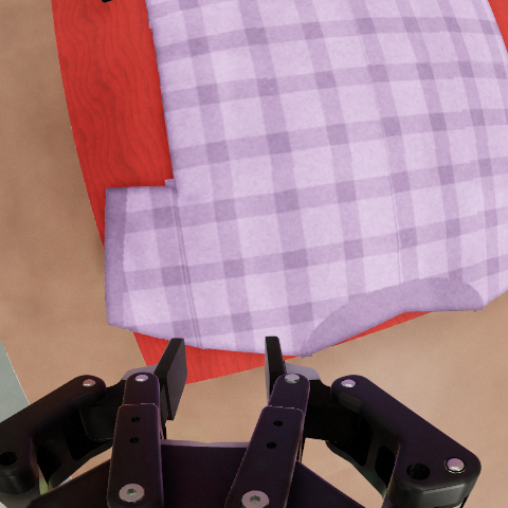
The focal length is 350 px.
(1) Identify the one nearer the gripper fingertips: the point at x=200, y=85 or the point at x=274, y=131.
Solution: the point at x=274, y=131
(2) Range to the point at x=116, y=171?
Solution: roughly 224 mm
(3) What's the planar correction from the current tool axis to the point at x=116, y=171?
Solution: left by 80 mm, up by 92 mm
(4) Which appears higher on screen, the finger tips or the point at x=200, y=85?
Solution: the point at x=200, y=85
